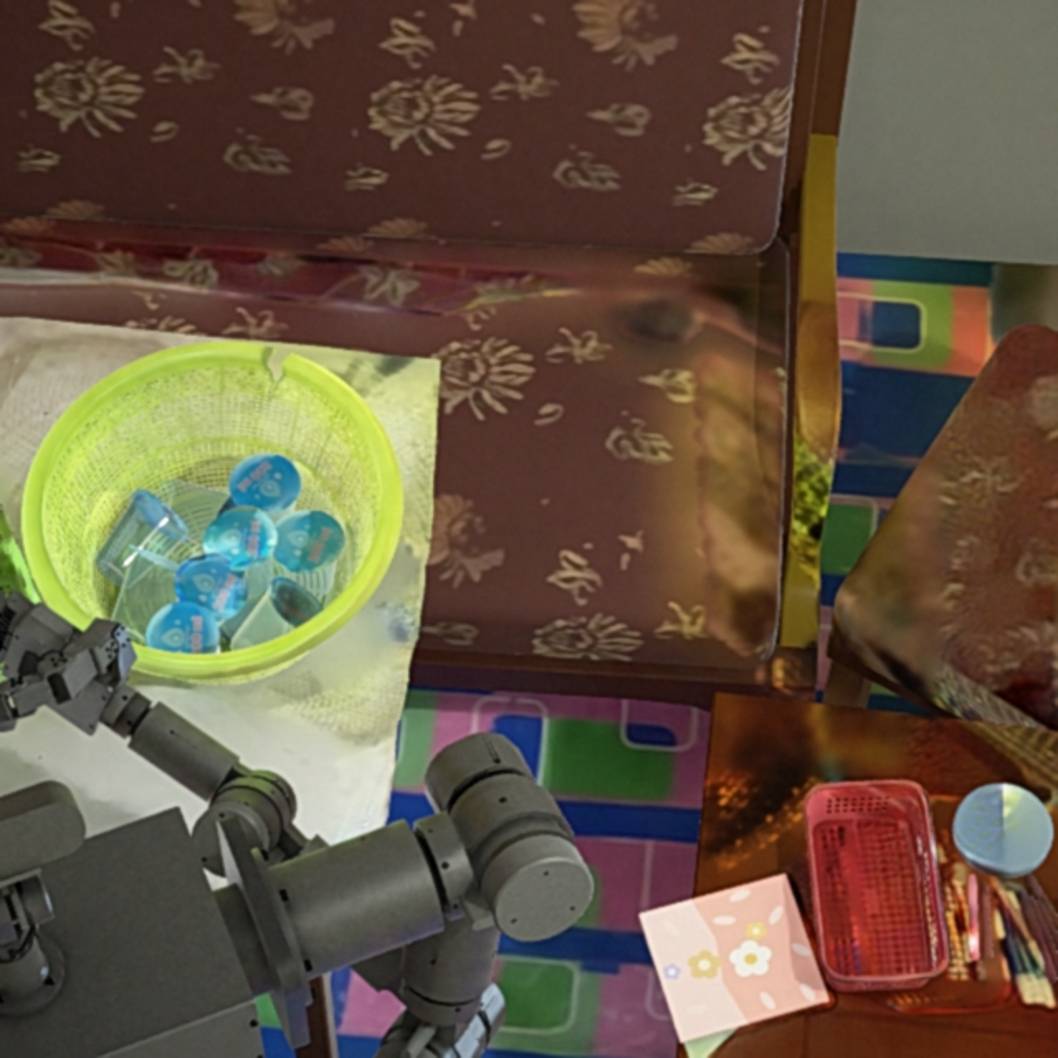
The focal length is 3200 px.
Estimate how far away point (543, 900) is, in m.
2.50
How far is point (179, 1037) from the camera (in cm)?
238.5
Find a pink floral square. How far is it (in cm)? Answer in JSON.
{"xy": [693, 951], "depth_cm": 341.2}
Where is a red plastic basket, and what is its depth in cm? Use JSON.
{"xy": [865, 923], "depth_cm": 343.6}
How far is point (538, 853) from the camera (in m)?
2.48
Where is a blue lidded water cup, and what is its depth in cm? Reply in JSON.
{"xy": [136, 528], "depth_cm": 311.3}
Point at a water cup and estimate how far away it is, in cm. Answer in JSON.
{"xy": [296, 541], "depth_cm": 307.9}
